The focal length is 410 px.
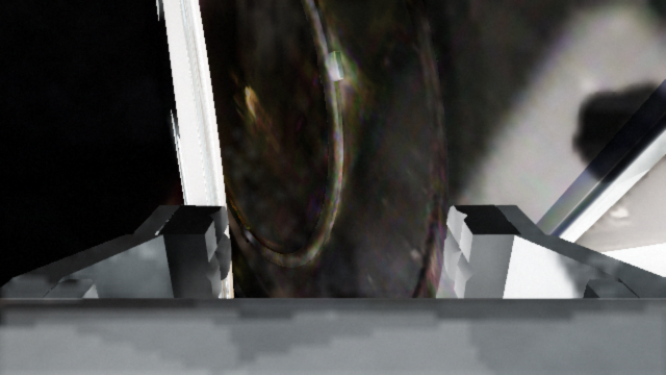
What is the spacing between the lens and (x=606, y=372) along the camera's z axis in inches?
1.50

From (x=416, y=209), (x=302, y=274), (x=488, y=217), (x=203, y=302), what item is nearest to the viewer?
(x=203, y=302)

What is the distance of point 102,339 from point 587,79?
0.388ft

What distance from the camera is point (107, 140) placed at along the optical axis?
0.509 meters

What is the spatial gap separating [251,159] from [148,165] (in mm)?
261

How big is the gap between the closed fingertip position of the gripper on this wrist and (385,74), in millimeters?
108

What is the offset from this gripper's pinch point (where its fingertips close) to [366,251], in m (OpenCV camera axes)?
(0.018, 0.026, 0.135)

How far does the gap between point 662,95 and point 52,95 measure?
511 mm

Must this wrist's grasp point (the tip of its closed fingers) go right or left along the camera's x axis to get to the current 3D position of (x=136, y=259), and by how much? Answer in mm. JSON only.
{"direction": "left", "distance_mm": 38}

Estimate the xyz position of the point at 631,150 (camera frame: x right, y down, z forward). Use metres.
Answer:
(0.074, -0.009, 0.102)

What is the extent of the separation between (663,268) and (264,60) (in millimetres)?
245

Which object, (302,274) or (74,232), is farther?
(74,232)

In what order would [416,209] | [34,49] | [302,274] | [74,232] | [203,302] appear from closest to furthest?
1. [203,302]
2. [416,209]
3. [302,274]
4. [34,49]
5. [74,232]

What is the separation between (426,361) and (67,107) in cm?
52.3

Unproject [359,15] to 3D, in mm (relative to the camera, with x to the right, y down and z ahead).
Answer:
(12, -80, 193)

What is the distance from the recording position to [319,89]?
0.777ft

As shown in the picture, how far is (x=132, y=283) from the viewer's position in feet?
0.254

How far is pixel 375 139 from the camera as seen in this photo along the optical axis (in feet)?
0.676

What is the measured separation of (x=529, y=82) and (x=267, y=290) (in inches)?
13.01

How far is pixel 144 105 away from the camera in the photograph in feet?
1.648

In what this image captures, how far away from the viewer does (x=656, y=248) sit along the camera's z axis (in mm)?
157

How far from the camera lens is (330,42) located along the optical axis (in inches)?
8.56

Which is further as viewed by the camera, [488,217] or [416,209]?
[416,209]

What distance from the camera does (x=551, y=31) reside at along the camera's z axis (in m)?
0.111

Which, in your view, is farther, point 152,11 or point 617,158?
point 152,11

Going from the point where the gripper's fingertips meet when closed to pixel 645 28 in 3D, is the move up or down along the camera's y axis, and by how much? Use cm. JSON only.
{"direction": "up", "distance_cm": 4.6}

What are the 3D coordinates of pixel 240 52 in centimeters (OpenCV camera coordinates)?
(-7.0, -10.3, 31.6)
